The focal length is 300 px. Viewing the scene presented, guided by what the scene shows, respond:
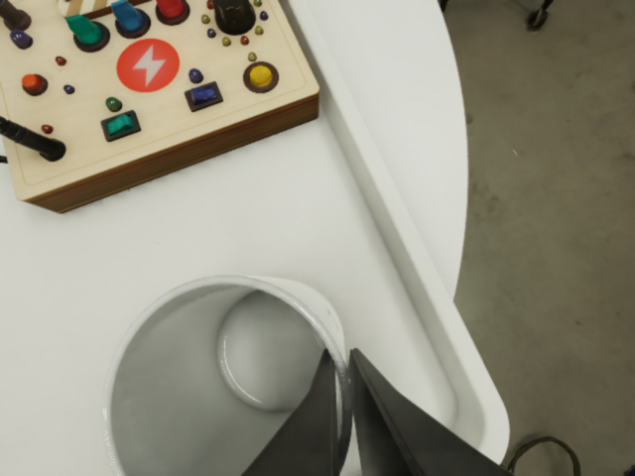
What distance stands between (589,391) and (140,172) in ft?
4.048

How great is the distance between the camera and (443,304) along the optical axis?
0.569 feet

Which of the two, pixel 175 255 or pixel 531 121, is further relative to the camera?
pixel 531 121

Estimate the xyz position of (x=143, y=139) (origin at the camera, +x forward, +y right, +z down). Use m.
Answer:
(0.187, -0.107, -0.061)

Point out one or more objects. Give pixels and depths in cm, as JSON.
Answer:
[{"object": "black cable plug", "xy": [28, 136], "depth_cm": 16.6}, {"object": "office chair", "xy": [543, 15], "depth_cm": 107.7}]

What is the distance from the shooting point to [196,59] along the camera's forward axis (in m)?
0.199

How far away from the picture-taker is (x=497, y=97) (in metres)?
1.068

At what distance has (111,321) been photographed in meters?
0.195

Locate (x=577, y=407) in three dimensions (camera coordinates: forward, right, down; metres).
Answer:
(0.874, 0.747, 0.485)

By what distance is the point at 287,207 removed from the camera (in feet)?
0.688

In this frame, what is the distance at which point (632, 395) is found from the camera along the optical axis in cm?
88.2

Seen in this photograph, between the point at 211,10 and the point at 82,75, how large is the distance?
9.4 cm

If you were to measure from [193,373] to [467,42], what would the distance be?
54.33 inches

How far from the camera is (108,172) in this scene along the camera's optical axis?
185 mm

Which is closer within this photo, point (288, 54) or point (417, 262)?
point (417, 262)

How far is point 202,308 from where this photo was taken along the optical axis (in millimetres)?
144

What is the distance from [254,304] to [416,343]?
10.5cm
